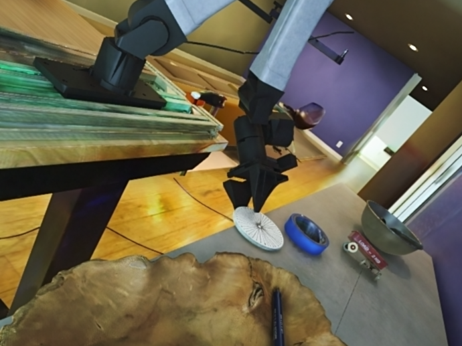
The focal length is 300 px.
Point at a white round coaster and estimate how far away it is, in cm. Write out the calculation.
Pixel: (266, 233)
Opposite edges: (237, 208), (278, 249)
Apparent size = √((278 − 237)² + (249 − 208)²) = 58 px
Real size ≈ 10.3 cm
Distance from the camera = focal length × real size / apparent size = 300 × 10.3 / 58 = 53.3 cm
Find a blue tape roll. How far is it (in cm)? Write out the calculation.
Pixel: (290, 229)
Opposite edges: (288, 218), (323, 250)
Apparent size = √((323 − 288)² + (250 − 218)²) = 47 px
Real size ≈ 9.1 cm
Distance from the camera = focal length × real size / apparent size = 300 × 9.1 / 47 = 58.1 cm
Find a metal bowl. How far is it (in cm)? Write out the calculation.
Pixel: (376, 235)
Opposite edges: (362, 212), (411, 252)
Apparent size = √((411 − 362)² + (252 − 212)²) = 63 px
Real size ≈ 16.4 cm
Distance from the camera = focal length × real size / apparent size = 300 × 16.4 / 63 = 78.1 cm
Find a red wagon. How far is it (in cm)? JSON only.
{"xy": [354, 245], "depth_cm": 65.1}
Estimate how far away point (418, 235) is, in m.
1.566
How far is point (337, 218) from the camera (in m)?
0.849
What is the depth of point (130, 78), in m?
0.459
